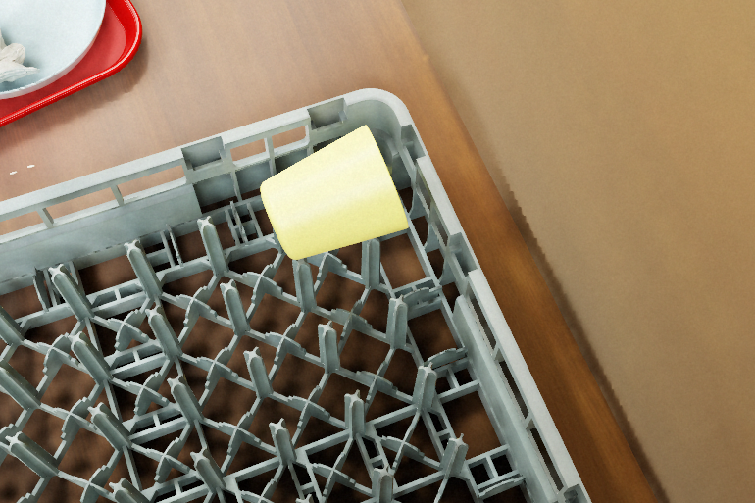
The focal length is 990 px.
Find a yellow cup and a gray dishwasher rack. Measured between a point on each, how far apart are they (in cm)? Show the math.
Yellow cup: pixel (362, 209), depth ≈ 65.0 cm
Gray dishwasher rack: pixel (13, 268), depth ≈ 74.0 cm
Gap in the image plane ≈ 27.0 cm
Depth gap = 74.0 − 65.0 = 9.0 cm
Straight-line distance = √(gap in the image plane² + depth gap²) = √(27.0² + 9.0²) = 28.5 cm
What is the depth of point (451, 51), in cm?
82.1
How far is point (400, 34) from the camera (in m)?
0.892
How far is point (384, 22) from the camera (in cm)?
89.7
